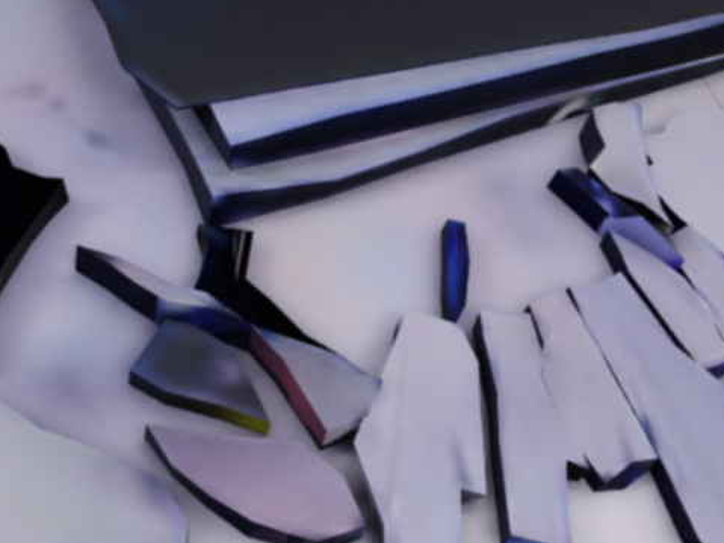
What's the z-distance of the narrow flat strip near x=587, y=378 from the camera? In centimetres, please. Just the number. Answer: 91.7
What depth does the camera see the point at x=365, y=83 at? In centimetres, please. Just the number. Answer: 101.2
The point at x=694, y=91 — depth? In centimetres, please. Just the number. Answer: 123.4
How far does the point at x=495, y=274 sit from the narrow flat strip near x=587, y=378? In centimetres, please. Just the number. Answer: 13.7
